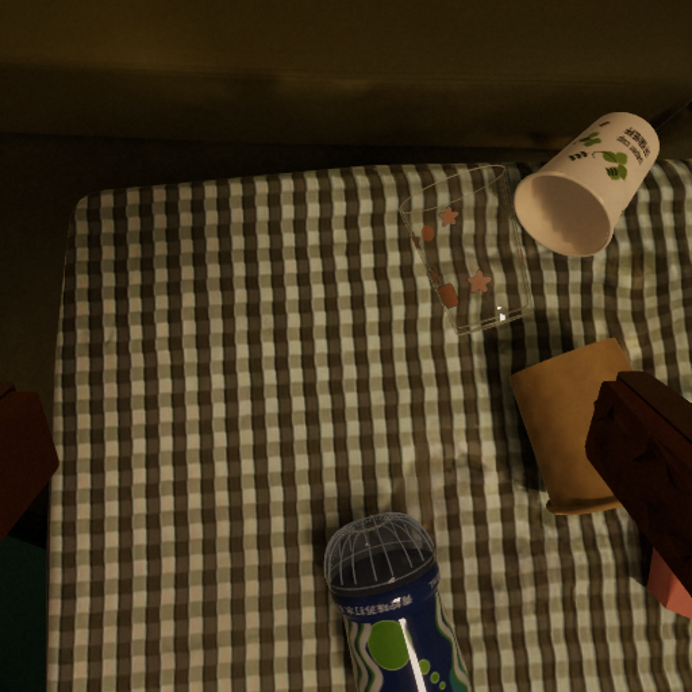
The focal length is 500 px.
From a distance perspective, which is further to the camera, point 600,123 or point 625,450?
point 600,123

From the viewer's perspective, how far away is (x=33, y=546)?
0.559 m

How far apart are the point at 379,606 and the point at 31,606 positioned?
48.1 cm

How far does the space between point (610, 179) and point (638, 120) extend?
59mm

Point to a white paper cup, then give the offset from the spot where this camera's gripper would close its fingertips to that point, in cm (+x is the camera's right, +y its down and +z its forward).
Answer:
(612, 157), offset (17.7, -13.3, 25.6)

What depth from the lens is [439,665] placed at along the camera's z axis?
0.921 feet

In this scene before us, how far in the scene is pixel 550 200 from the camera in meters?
0.379

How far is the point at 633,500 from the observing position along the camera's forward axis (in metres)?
0.058

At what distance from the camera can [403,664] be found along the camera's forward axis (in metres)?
0.276

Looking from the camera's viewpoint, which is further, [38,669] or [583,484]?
[38,669]

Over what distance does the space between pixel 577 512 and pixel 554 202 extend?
228 mm

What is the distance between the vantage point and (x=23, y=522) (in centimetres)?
64.6

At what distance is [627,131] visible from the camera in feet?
1.092

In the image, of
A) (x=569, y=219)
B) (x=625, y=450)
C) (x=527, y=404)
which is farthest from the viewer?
(x=569, y=219)

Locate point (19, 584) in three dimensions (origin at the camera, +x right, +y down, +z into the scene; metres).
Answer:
(-0.365, 0.267, 0.554)

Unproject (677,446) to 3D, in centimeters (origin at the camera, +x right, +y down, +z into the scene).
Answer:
(3.5, 1.1, 5.2)

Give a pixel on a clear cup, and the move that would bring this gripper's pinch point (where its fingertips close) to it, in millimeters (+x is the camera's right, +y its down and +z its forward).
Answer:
(452, 230), offset (70, -83, 246)

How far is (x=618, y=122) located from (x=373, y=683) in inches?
15.29

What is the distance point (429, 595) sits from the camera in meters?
0.288
